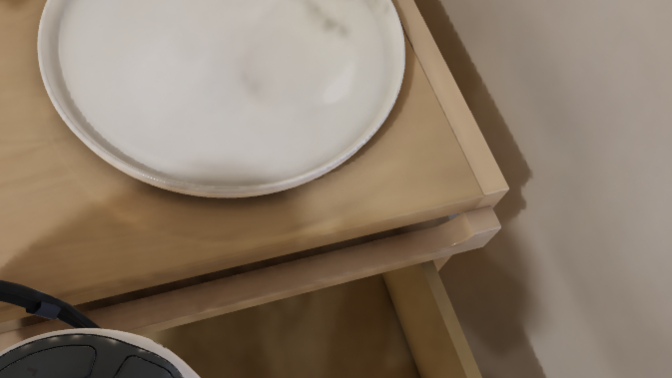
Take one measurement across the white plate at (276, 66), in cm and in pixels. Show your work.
Physical size ≈ 26.2 cm
Opposite edges: (38, 62), (405, 62)
Size in pixels = 405 − 38 = 367 px
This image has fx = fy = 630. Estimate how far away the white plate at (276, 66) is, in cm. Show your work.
Distance = focal length × physical size ÷ size in pixels = 630 × 26.2 ÷ 367 = 45.0 cm
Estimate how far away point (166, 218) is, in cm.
40.2
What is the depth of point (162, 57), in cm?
45.6
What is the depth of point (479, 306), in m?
0.745
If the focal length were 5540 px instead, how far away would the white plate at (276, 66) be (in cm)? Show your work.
Distance = focal length × physical size ÷ size in pixels = 5540 × 26.2 ÷ 367 = 395.5 cm
